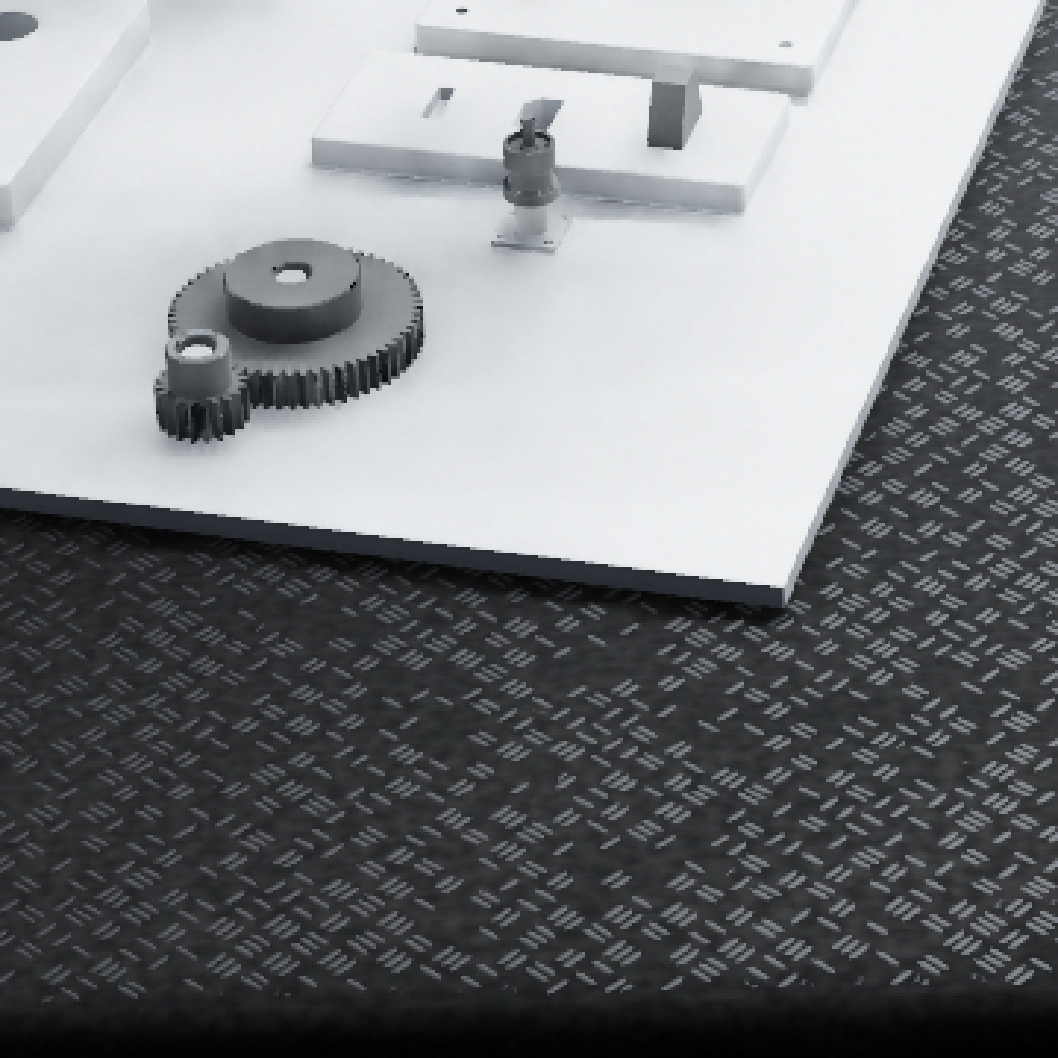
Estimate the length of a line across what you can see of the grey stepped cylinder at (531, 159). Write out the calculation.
True size ≈ 2.4 cm
Edge pixels: (531, 115), (531, 208)
Size in pixels = 208 − 115 = 93 px
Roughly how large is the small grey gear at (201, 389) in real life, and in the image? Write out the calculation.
True size ≈ 2.6 cm
Edge pixels: (201, 329), (201, 437)
Size in pixels = 437 − 329 = 108 px
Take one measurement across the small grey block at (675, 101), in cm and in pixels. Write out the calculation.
True size ≈ 2.2 cm
Edge pixels: (671, 149), (679, 64)
Size in pixels = √((679 − 671)² + (149 − 64)²) = 85 px
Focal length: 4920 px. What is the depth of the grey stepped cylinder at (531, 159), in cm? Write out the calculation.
Distance = focal length × true size ÷ size in pixels = 4920 × 2.4 ÷ 93 = 127.0 cm
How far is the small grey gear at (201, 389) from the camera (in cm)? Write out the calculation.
Distance = focal length × true size ÷ size in pixels = 4920 × 2.6 ÷ 108 = 118.4 cm
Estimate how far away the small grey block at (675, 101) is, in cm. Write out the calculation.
Distance = focal length × true size ÷ size in pixels = 4920 × 2.2 ÷ 85 = 127.3 cm
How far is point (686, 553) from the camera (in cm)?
113.3
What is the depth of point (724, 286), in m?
1.232
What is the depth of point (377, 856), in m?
1.050
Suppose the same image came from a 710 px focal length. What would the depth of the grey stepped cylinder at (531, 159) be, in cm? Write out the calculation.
Distance = focal length × true size ÷ size in pixels = 710 × 2.4 ÷ 93 = 18.3 cm
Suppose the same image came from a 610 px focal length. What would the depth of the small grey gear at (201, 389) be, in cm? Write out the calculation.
Distance = focal length × true size ÷ size in pixels = 610 × 2.6 ÷ 108 = 14.7 cm
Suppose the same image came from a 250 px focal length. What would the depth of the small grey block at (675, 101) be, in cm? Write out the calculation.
Distance = focal length × true size ÷ size in pixels = 250 × 2.2 ÷ 85 = 6.5 cm
